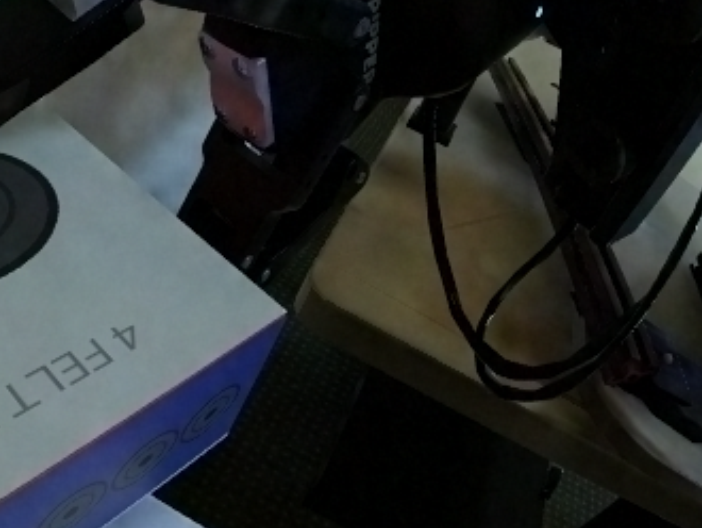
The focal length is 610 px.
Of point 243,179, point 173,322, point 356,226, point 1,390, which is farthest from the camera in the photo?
point 356,226

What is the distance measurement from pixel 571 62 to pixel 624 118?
0.029m

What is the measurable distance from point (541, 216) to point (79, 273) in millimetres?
438

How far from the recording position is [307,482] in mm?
1177

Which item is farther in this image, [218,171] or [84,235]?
[218,171]

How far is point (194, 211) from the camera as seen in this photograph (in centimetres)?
17.9

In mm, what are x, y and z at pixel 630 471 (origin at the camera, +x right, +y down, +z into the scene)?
(155, 111, 296)

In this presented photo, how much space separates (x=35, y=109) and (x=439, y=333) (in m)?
0.238

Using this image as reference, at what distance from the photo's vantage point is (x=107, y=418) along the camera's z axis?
73 millimetres

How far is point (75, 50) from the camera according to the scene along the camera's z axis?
3.31 inches

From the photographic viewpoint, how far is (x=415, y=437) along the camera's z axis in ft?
3.625

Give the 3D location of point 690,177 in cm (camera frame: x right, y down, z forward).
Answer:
(52.6, -13.1, 83.2)

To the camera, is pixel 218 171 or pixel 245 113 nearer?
pixel 245 113

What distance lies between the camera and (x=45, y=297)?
0.084 meters

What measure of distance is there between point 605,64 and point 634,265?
1.075 feet

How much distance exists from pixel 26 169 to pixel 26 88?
2.7 cm

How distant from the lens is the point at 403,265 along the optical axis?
348 mm

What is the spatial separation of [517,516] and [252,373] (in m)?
1.100

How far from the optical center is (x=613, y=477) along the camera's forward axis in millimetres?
301

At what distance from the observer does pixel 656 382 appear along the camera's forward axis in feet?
1.026

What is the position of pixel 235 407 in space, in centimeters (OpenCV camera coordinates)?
(-2.3, 2.8, 11.6)

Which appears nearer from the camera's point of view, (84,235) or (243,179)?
(84,235)

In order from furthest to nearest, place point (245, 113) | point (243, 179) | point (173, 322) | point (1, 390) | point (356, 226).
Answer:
point (356, 226) → point (243, 179) → point (245, 113) → point (173, 322) → point (1, 390)
